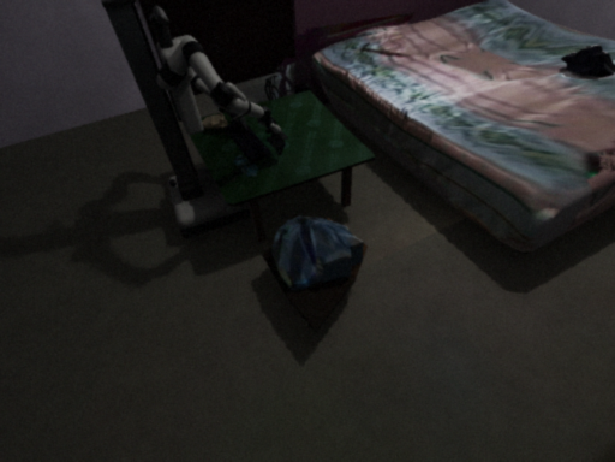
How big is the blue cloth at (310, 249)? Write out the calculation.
Physical span ≈ 40.7 cm
Opposite edges: (275, 260), (356, 237)
Apparent span = √((356 - 275)² + (260 - 237)²) = 84 px
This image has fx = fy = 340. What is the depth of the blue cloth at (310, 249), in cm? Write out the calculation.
Depth = focal length · physical span / apparent span = 340 · 40.7 / 84 = 164.7 cm
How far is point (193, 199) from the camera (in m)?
2.097
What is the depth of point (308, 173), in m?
1.828
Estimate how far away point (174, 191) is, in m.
2.157
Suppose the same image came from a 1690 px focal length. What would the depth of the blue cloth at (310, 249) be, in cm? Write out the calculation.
Depth = focal length · physical span / apparent span = 1690 · 40.7 / 84 = 818.8 cm
